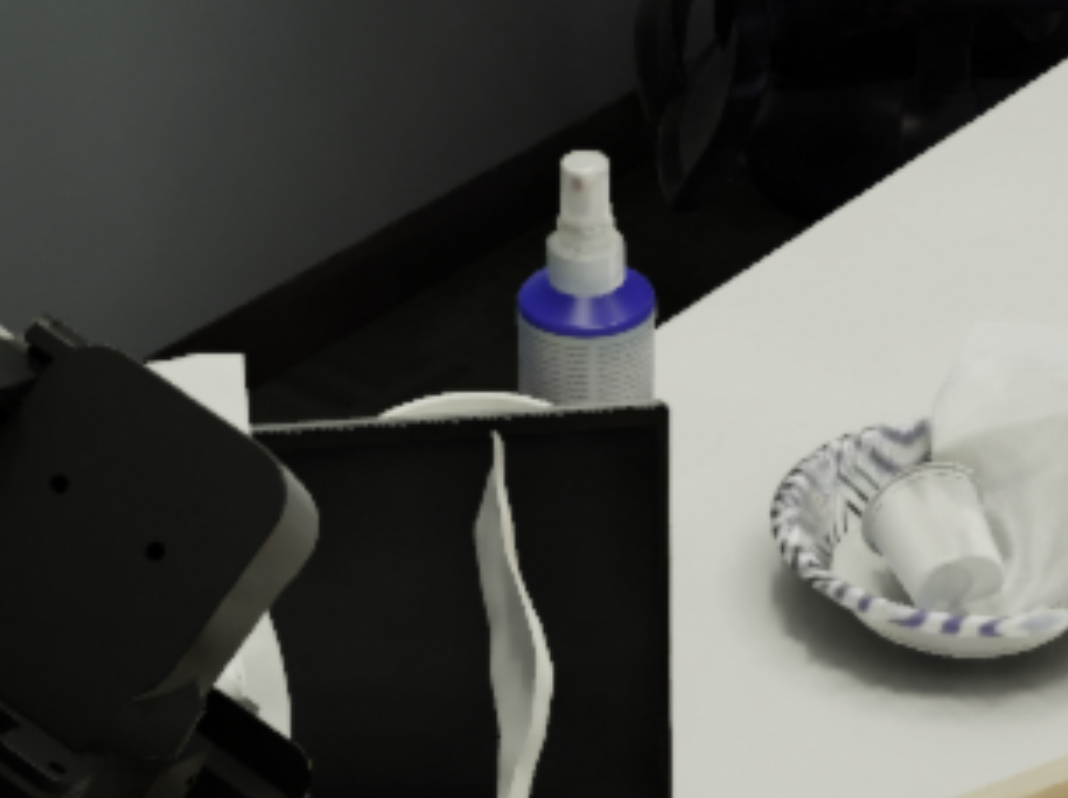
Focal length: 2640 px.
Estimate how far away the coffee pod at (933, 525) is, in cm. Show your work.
Real span ≈ 5.8 cm
Endpoints: (893, 476), (989, 594)
Apparent span = √((989 − 893)² + (594 − 476)²) = 152 px
Distance = focal length × real span / apparent span = 2640 × 5.8 / 152 = 100.7 cm
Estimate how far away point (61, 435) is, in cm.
43.5
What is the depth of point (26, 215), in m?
2.229
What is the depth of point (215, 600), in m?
0.426
